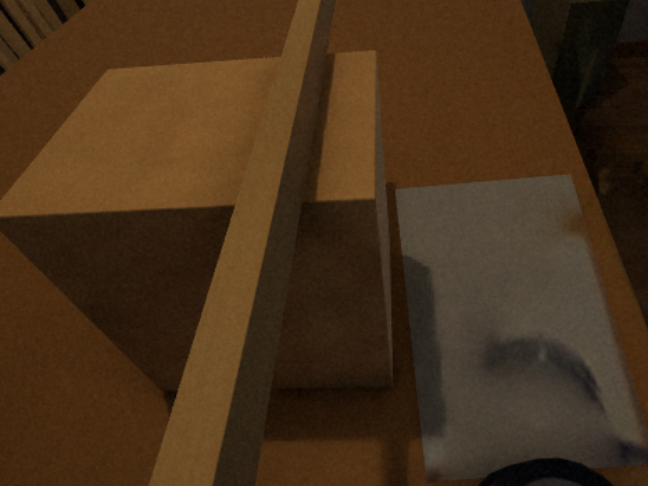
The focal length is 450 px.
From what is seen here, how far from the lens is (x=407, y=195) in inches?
13.50

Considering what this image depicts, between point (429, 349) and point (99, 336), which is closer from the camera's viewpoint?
point (429, 349)

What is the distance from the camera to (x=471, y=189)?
33.6 cm

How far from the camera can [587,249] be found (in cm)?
28.2

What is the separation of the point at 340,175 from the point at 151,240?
7.1cm

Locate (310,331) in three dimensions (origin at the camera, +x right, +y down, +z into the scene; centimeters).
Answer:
(-0.6, 4.0, 20.6)

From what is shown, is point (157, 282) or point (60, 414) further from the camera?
point (60, 414)

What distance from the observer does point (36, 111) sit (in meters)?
0.52

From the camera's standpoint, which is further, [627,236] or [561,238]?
[627,236]

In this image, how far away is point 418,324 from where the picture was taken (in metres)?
0.27

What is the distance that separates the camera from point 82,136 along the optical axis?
0.19m

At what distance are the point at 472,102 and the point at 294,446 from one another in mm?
340

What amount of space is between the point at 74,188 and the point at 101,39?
0.57m

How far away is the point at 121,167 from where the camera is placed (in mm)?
173

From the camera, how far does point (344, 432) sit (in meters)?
0.23

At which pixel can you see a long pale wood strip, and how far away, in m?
[214, 383], 0.084 m

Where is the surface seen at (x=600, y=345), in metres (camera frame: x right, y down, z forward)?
(0.155, 0.057, 0.238)

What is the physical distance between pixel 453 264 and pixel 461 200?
0.06m
